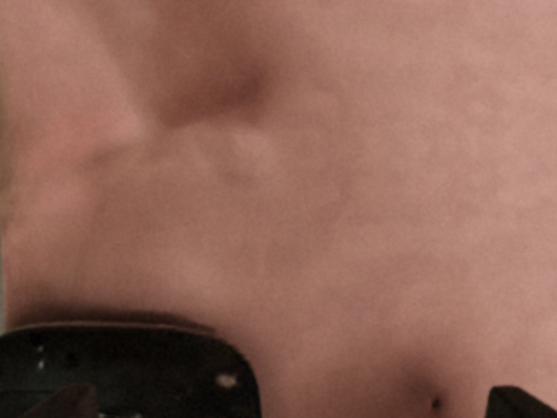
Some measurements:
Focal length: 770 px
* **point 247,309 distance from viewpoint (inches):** 6.3
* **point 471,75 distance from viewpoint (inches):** 6.3
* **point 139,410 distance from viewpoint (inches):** 5.9
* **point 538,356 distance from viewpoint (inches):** 6.4
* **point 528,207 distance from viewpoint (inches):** 6.3
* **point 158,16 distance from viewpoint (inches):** 6.2
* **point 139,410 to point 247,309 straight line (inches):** 1.2
